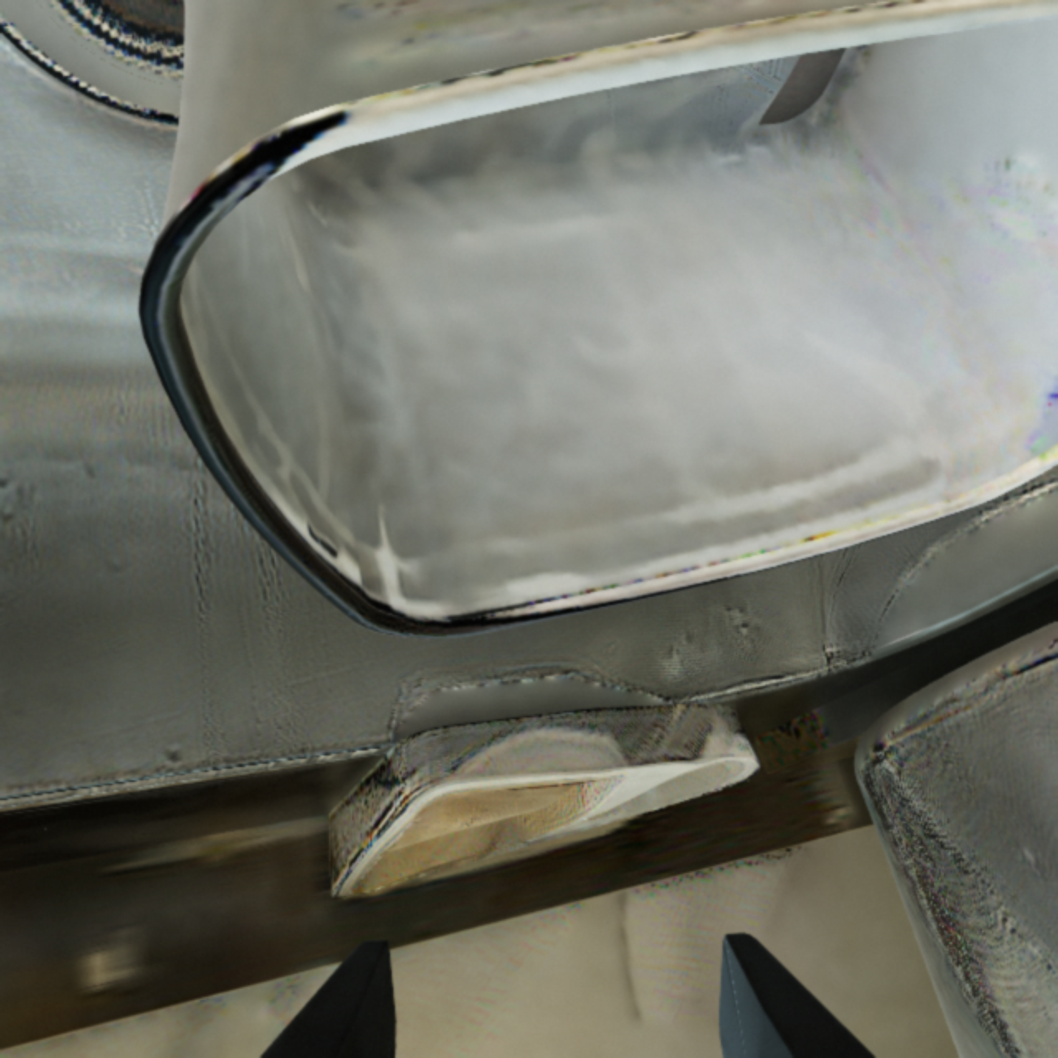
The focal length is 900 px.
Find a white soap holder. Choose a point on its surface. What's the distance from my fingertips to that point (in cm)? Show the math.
Where the fingertips would meet: at (556, 981), depth: about 10.1 cm
White soap holder: at (625, 759), depth: about 30.8 cm
Forward = object depth - fingertip depth = 30.8 - 10.1 = 20.7 cm
Right of the fingertips: about 3.0 cm
Down from the fingertips: about 2.8 cm
Distance = sqrt(forward^2 + right^2 + down^2) = sqrt(20.7^2 + 3.0^2 + 2.8^2) = 21.1 cm
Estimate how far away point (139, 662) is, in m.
0.280
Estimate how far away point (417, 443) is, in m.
0.216
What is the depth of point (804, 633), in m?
0.375
